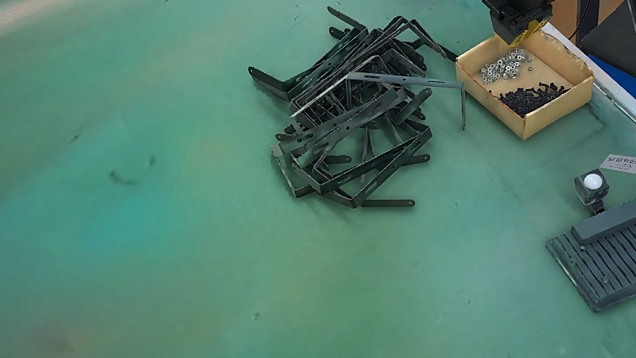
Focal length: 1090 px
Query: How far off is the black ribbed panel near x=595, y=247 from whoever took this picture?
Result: 1.43 m
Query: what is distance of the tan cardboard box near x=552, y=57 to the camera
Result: 1.67 m
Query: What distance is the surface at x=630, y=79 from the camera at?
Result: 2.06 m
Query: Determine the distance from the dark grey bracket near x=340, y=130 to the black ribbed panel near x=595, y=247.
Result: 0.40 m
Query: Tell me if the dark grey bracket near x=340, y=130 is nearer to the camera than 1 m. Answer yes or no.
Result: No
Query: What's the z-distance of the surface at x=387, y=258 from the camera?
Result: 1.49 m
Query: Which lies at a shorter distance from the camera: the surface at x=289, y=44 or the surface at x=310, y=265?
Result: The surface at x=310, y=265
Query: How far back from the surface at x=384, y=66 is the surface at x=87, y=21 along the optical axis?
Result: 0.26 m
